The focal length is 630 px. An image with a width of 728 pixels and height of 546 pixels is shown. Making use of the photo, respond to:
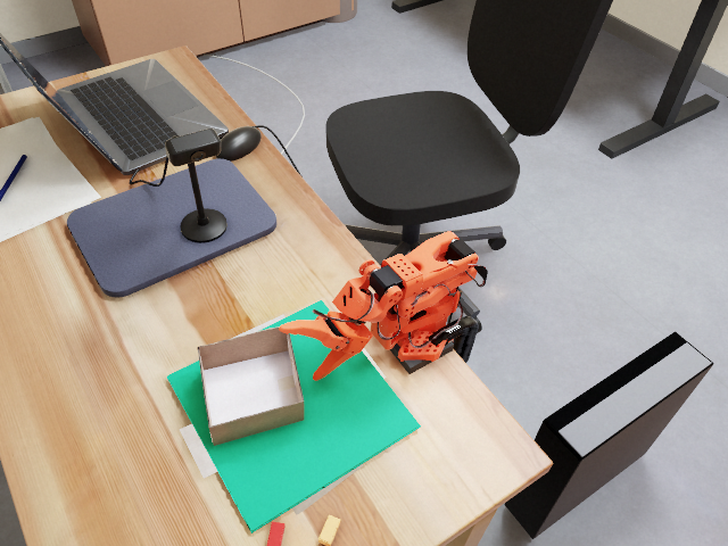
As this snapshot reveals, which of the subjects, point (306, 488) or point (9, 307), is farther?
point (9, 307)

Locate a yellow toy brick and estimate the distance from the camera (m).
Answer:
(325, 539), 0.733 m

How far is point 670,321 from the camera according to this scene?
189.3cm

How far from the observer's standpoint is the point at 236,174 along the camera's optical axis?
1.140 metres

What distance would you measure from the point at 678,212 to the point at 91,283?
1986 millimetres

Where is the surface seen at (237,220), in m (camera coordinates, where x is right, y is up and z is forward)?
(-0.214, 0.089, 1.064)

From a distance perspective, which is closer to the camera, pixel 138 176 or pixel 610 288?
pixel 138 176

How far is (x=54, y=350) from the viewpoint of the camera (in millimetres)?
899

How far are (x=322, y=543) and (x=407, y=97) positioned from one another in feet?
4.483

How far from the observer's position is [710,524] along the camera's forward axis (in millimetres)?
1486

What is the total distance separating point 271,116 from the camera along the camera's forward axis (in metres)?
2.568

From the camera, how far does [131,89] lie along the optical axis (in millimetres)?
1299

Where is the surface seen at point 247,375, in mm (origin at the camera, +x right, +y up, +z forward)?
(-161, -142, 869)

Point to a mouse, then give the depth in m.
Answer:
(238, 147), 1.181 m

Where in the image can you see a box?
(270, 393)

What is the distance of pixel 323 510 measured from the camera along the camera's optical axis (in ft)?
2.518

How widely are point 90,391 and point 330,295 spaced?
0.368m

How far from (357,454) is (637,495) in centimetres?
103.6

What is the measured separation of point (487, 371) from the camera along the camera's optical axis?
176.2 centimetres

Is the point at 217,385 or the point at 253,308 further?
the point at 253,308
